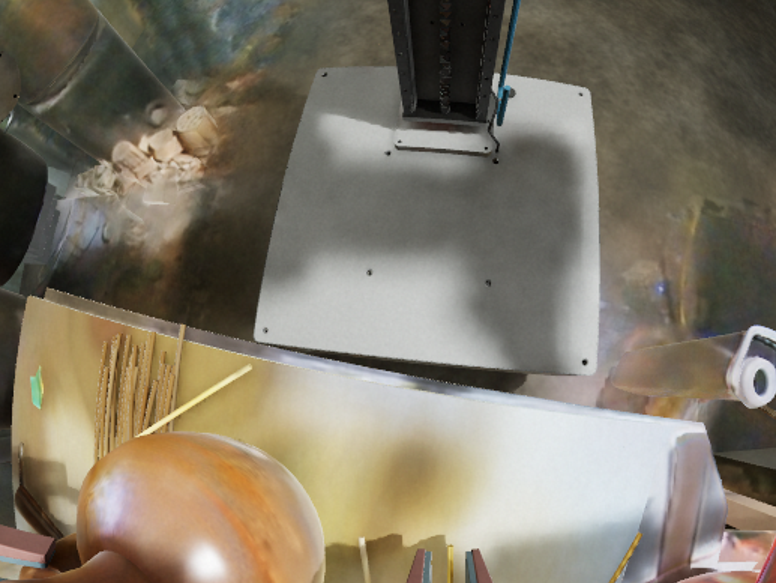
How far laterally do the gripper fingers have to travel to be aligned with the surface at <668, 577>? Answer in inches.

6.8 inches to the right

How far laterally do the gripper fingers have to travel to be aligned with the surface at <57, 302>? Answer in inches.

15.0 inches to the left

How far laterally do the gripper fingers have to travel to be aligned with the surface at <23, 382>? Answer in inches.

17.0 inches to the left

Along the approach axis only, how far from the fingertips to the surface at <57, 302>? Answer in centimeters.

Roughly 5.6 centimeters

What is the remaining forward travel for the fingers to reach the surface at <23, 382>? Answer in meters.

Roughly 0.046 meters

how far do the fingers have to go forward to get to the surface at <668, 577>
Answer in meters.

Roughly 0.058 meters

